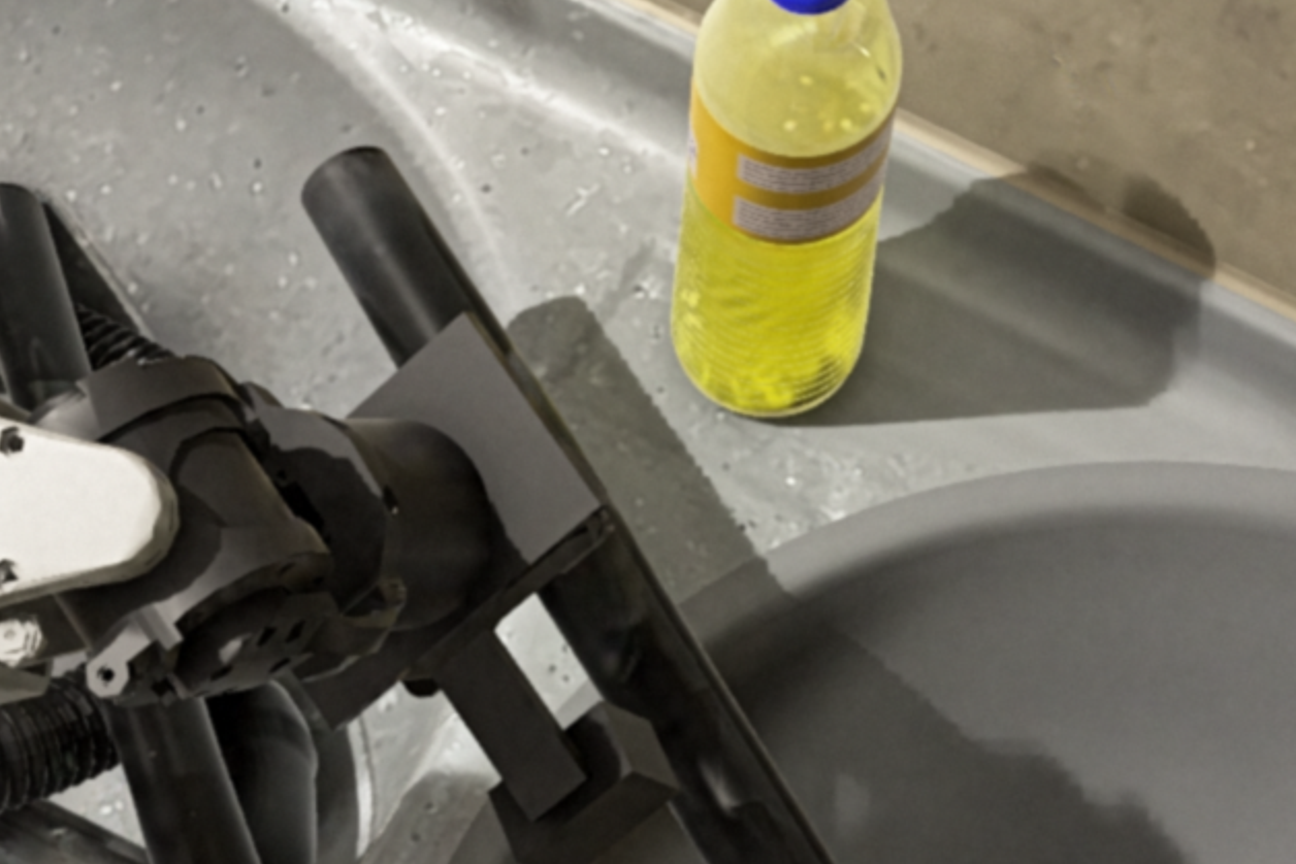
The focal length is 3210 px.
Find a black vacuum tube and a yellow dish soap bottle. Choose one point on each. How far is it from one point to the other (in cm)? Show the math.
Black vacuum tube: at (733, 803), depth ≈ 90.5 cm
Yellow dish soap bottle: at (810, 126), depth ≈ 93.0 cm
Offset across the image ≈ 19.6 cm
Depth offset = 93.0 - 90.5 = 2.5 cm
Straight-line distance = sqrt(offset across the image^2 + depth offset^2) = sqrt(19.6^2 + 2.5^2) = 19.8 cm
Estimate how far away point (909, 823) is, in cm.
116.7
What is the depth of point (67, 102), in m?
1.239
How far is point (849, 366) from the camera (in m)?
1.084
